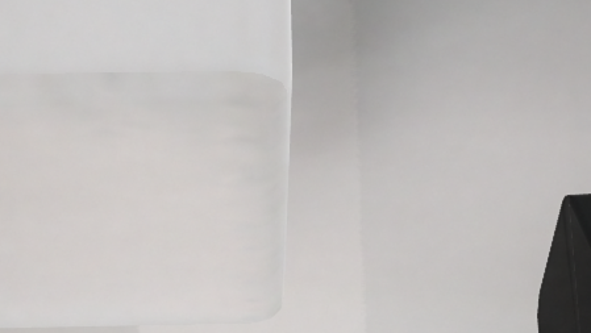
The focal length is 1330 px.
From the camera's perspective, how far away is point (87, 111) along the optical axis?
71 mm

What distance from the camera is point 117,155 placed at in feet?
0.254

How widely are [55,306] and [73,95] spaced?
4.3 centimetres

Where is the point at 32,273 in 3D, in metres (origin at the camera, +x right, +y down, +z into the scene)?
(-0.020, 0.008, 0.100)

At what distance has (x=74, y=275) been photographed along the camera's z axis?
101 millimetres

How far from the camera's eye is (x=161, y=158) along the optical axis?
0.255 feet

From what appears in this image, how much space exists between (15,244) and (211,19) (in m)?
0.031

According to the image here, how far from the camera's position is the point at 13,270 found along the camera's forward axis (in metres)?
0.099

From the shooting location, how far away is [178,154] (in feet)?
0.253

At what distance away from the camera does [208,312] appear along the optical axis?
0.368ft

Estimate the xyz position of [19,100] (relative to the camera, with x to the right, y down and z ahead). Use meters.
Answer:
(-0.015, -0.003, 0.070)

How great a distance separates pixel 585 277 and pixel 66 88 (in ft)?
0.127

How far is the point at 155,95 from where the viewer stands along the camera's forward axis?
7.0 cm

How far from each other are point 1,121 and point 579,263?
1.59 inches

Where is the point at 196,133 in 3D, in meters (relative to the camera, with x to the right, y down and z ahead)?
(-0.006, -0.002, 0.074)

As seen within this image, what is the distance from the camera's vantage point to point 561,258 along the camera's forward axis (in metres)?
0.096
